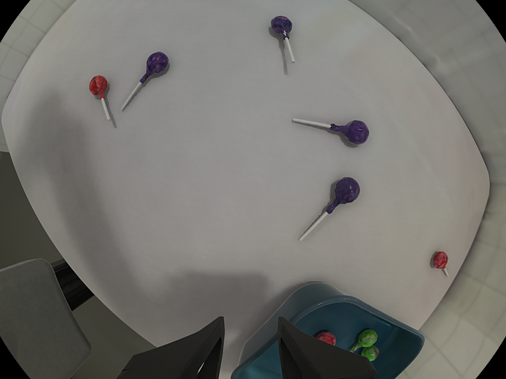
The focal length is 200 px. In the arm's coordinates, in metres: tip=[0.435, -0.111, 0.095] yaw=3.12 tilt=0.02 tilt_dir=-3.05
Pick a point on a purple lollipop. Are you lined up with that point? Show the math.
Purple lollipop: pixel (355, 130)
Going straight down, the gripper lands at: (249, 270)
Error right in the image ≈ 0.104 m
Error up in the image ≈ 0.145 m
Image right, in the arm's axes = (cos(yaw), sin(yaw)) = (cos(3.12), sin(3.12)) = (-1.000, 0.022)
Image up, in the arm's axes = (-sin(yaw), cos(yaw)) = (-0.022, -1.000)
Move = error right · image right + error up · image up = 0.104 · (-1.000, 0.022) + 0.145 · (-0.022, -1.000) = (-0.107, -0.143) m
Goal = tip + move = (0.435, -0.111) + (-0.107, -0.143) = (0.328, -0.254) m
Distance to move = √((-0.107)² + (-0.143)²) = 0.179 m
Lined up (within 0.02 m)? 0.179 ≥ 0.02, so no
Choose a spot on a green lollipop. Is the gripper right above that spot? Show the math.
Green lollipop: pixel (369, 338)
Going straight down, the gripper lands at: (249, 270)
Error right in the image ≈ 0.155 m
Error up in the image ≈ -0.110 m
Image right, in the arm's axes = (cos(yaw), sin(yaw)) = (cos(3.12), sin(3.12)) = (-1.000, 0.022)
Image up, in the arm's axes = (-sin(yaw), cos(yaw)) = (-0.022, -1.000)
Move = error right · image right + error up · image up = 0.155 · (-1.000, 0.022) + (-0.110) · (-0.022, -1.000) = (-0.153, 0.113) m
Goal = tip + move = (0.435, -0.111) + (-0.153, 0.113) = (0.282, 0.002) m
Distance to move = √((-0.153)² + 0.113²) = 0.190 m
Lined up (within 0.02 m)? 0.190 ≥ 0.02, so no
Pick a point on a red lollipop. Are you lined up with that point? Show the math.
Red lollipop: pixel (99, 85)
Going straight down, the gripper lands at: (249, 270)
Error right in the image ≈ -0.185 m
Error up in the image ≈ 0.213 m
Image right, in the arm's axes = (cos(yaw), sin(yaw)) = (cos(3.12), sin(3.12)) = (-1.000, 0.022)
Image up, in the arm's axes = (-sin(yaw), cos(yaw)) = (-0.022, -1.000)
Move = error right · image right + error up · image up = -0.185 · (-1.000, 0.022) + 0.213 · (-0.022, -1.000) = (0.180, -0.217) m
Goal = tip + move = (0.435, -0.111) + (0.180, -0.217) = (0.615, -0.328) m
Distance to move = √(0.180² + (-0.217)²) = 0.282 m
Lined up (within 0.02 m)? 0.282 ≥ 0.02, so no
